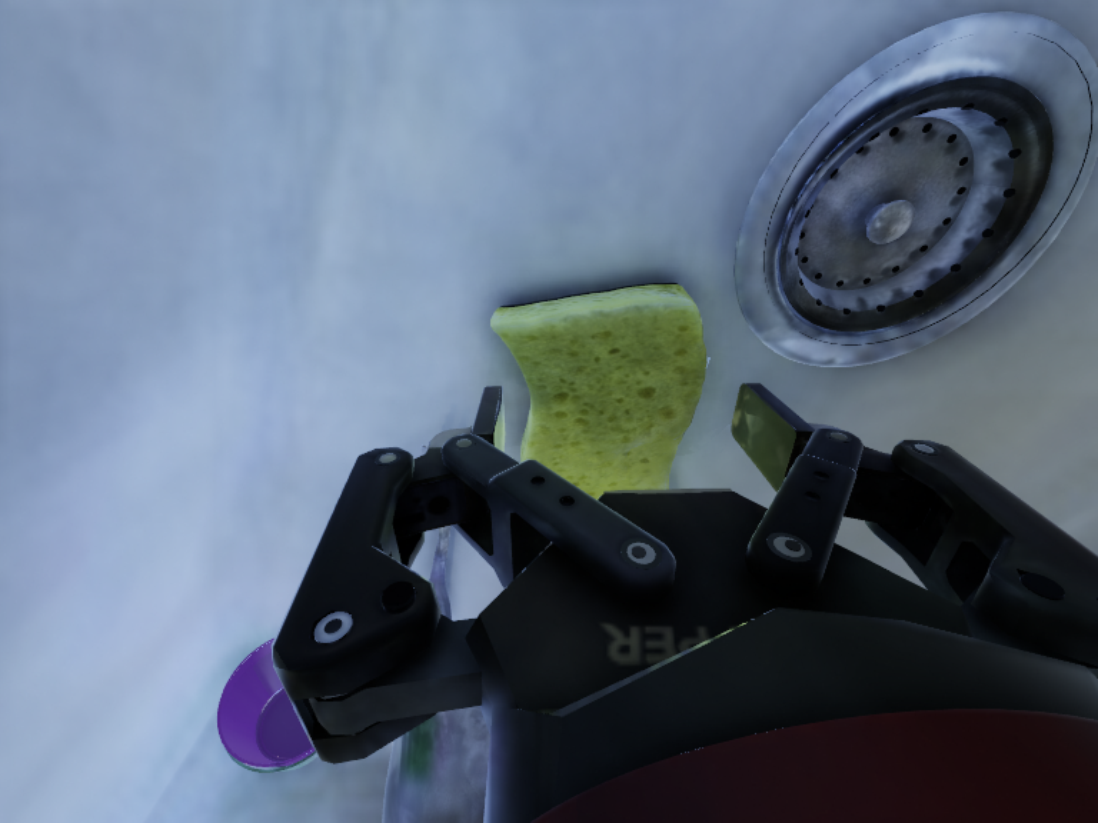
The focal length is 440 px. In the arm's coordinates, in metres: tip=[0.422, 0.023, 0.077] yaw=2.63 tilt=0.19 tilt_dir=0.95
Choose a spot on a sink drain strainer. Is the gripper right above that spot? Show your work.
Sink drain strainer: at (872, 216)
Going straight down, the gripper lands at: (609, 368)
Offset right in the image ~ 0.092 m
Offset up in the image ~ 0.059 m
Image right, in the arm's axes = (cos(yaw), sin(yaw)) = (cos(2.63), sin(2.63)) = (-0.872, 0.490)
Image up, in the arm's axes = (-sin(yaw), cos(yaw)) = (-0.490, -0.872)
Move = offset right * image right + offset up * image up = 0.092 * (-0.872, 0.490) + 0.059 * (-0.490, -0.872) = (-0.109, -0.006) m
New position = tip + move = (0.422, 0.023) + (-0.109, -0.006) = (0.313, 0.017) m
Length of the move = sqrt((-0.109)**2 + (-0.006)**2) = 0.109 m
Lined up (within 0.02 m)? 0.109 >= 0.02, so no
